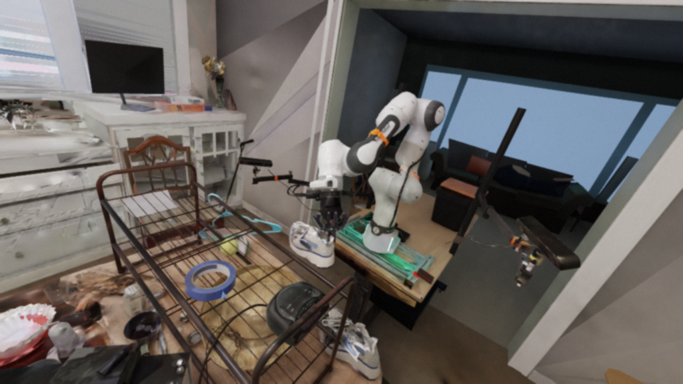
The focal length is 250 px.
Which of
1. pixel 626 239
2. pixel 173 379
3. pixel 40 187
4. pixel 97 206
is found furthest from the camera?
pixel 97 206

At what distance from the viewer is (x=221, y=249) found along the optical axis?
905 mm

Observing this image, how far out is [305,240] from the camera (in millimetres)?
857

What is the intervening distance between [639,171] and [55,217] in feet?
11.01

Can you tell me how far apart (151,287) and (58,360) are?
0.28 metres

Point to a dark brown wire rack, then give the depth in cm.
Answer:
[191, 311], 52.4 cm

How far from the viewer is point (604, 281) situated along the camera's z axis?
4.300 feet

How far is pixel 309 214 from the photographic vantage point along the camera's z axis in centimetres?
238.7

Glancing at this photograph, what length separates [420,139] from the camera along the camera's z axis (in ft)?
3.49

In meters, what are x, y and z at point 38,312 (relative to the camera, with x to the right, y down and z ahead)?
(-0.871, 0.346, 0.715)

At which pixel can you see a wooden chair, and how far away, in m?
(147, 141), 1.793 m

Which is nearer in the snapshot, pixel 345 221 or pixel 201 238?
pixel 345 221

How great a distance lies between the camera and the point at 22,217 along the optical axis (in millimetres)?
1490

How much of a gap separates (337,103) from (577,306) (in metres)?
2.06

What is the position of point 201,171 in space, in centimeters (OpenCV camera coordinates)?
(-132.0, -19.8, 234.9)

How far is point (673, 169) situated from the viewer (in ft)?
3.59

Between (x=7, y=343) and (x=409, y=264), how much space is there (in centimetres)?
132.5

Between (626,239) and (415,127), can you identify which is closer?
(415,127)

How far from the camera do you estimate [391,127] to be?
0.86 metres
